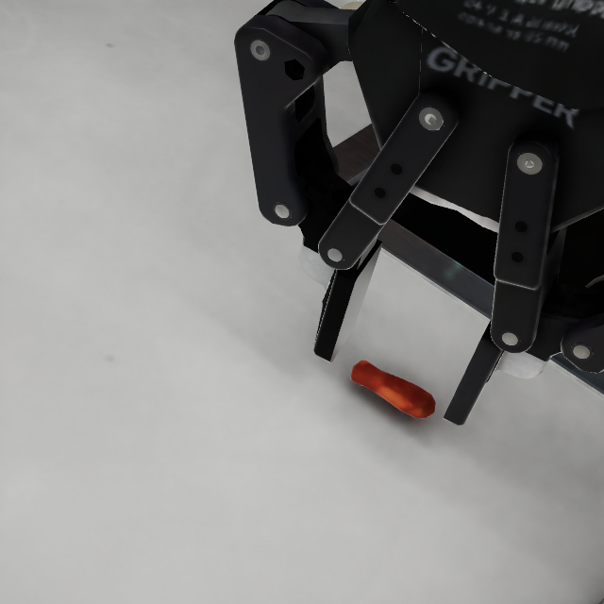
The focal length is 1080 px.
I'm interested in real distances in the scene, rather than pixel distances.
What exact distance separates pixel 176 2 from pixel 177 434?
0.818ft

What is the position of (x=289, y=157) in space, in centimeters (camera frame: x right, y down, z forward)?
(-0.3, -3.9, 28.8)

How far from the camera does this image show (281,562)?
11.68 inches

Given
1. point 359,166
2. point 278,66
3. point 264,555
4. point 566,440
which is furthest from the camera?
point 359,166

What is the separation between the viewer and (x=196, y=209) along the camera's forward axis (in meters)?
0.394

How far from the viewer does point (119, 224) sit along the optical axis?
38.0cm

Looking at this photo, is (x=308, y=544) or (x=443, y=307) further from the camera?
(x=443, y=307)

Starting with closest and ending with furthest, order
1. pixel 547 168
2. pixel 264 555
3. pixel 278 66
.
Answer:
1. pixel 547 168
2. pixel 278 66
3. pixel 264 555

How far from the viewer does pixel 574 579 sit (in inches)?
12.32

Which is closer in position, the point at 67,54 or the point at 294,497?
the point at 294,497

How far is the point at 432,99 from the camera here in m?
0.253

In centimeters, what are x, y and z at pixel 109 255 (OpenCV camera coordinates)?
(-6.6, -1.6, 36.8)

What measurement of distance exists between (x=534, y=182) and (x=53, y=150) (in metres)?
0.211

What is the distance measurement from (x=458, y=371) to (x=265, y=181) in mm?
109

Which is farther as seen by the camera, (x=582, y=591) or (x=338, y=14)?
(x=582, y=591)

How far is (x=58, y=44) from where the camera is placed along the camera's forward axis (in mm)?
450

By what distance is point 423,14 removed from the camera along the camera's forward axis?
0.743 ft

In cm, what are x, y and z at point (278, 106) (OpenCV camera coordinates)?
(-0.6, -5.0, 27.7)

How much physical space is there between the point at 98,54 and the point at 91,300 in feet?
0.477

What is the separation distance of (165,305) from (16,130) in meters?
0.102

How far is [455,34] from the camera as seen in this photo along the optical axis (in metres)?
0.222

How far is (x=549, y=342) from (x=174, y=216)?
0.155 metres

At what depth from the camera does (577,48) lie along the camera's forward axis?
0.213 meters
